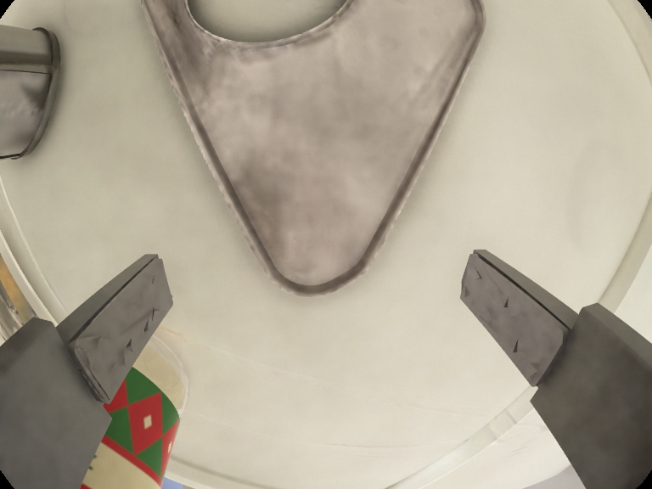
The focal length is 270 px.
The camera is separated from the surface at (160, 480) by 7.5 cm.
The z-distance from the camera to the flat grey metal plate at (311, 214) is 10.8 cm.
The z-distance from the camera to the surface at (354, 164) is 10.1 cm.
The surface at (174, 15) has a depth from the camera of 7.1 cm.
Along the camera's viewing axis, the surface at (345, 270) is 12.0 cm out.
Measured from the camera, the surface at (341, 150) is 9.8 cm away.
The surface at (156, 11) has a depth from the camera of 7.2 cm.
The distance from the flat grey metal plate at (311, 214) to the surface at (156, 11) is 11.9 cm.
